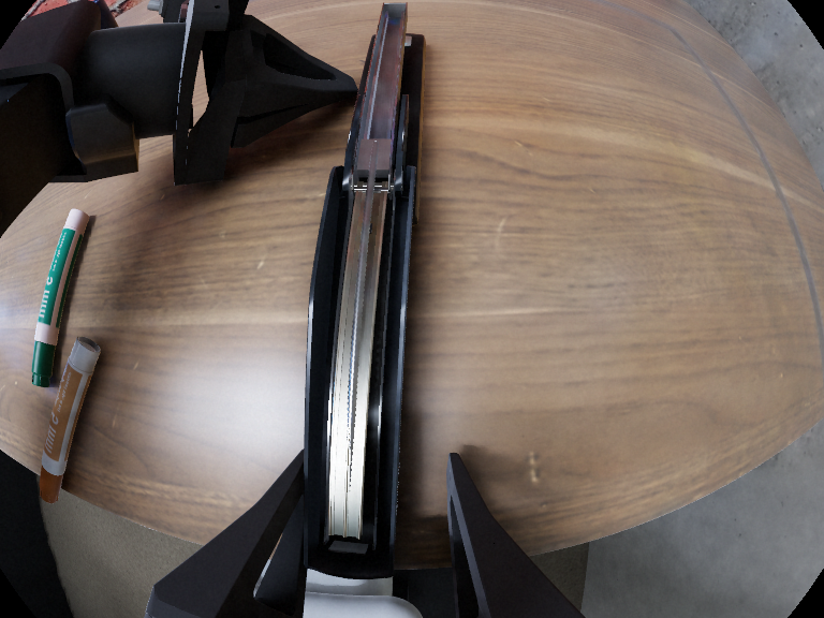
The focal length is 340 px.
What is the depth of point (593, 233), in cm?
14.8
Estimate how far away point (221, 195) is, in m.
0.153
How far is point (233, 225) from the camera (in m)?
0.148
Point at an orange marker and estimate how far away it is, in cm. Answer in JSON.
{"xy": [67, 400], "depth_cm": 10.9}
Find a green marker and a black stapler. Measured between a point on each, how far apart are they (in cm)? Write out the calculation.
Green marker: pixel (49, 328), depth ≈ 12.2 cm
Black stapler: pixel (338, 352), depth ≈ 10.4 cm
Offset across the image ≈ 20.6 cm
Depth offset = 12.2 − 10.4 = 1.8 cm
Total distance = √(offset across the image² + depth offset²) = √(20.6² + 1.8²) = 20.7 cm
